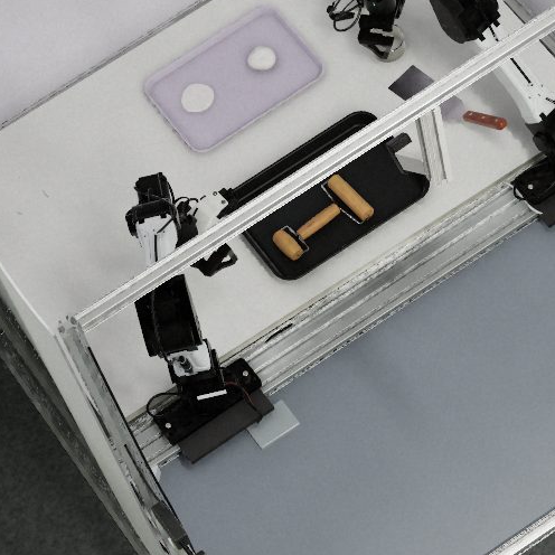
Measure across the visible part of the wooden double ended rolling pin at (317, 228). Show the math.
True span ~ 17.9 cm
Opposite edges: (289, 257), (355, 191)
Apparent span = sqrt((355 - 289)**2 + (257 - 191)**2) = 93 px
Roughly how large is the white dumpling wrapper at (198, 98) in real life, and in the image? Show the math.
True span ~ 6.4 cm
Opposite edges: (181, 98), (213, 98)
Apparent span = 213 - 181 = 32 px
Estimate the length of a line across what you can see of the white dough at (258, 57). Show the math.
True span ~ 5.3 cm
Opposite edges: (248, 56), (275, 60)
Apparent span = sqrt((275 - 248)**2 + (60 - 56)**2) = 27 px
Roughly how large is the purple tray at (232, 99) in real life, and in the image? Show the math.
True span ~ 31.2 cm
Opposite edges: (167, 121), (299, 35)
Apparent span = sqrt((299 - 167)**2 + (121 - 35)**2) = 158 px
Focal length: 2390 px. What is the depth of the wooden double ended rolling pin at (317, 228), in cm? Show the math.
Distance = focal length * true span / apparent span = 2390 * 17.9 / 93 = 460.0 cm
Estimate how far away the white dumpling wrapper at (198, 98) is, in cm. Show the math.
Distance = focal length * true span / apparent span = 2390 * 6.4 / 32 = 478.0 cm
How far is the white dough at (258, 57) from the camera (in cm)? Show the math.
Distance = focal length * true span / apparent span = 2390 * 5.3 / 27 = 469.1 cm
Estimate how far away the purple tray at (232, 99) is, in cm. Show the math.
Distance = focal length * true span / apparent span = 2390 * 31.2 / 158 = 471.9 cm
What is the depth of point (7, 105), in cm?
469.7
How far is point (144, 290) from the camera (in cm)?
334.6
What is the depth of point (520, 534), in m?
4.12
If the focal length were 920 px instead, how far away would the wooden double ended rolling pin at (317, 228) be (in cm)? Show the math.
Distance = focal length * true span / apparent span = 920 * 17.9 / 93 = 177.1 cm
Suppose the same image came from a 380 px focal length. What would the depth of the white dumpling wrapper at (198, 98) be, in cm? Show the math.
Distance = focal length * true span / apparent span = 380 * 6.4 / 32 = 76.0 cm
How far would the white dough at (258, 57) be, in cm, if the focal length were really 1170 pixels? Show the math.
Distance = focal length * true span / apparent span = 1170 * 5.3 / 27 = 229.7 cm
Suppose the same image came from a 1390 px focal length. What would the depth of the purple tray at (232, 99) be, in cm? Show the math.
Distance = focal length * true span / apparent span = 1390 * 31.2 / 158 = 274.5 cm
